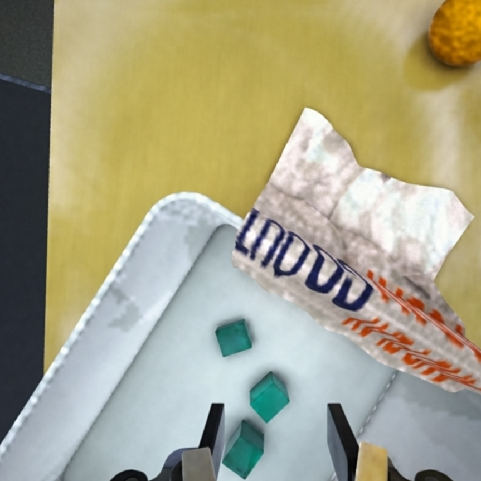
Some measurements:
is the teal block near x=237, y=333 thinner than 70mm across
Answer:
yep
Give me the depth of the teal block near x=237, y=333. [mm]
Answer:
311mm
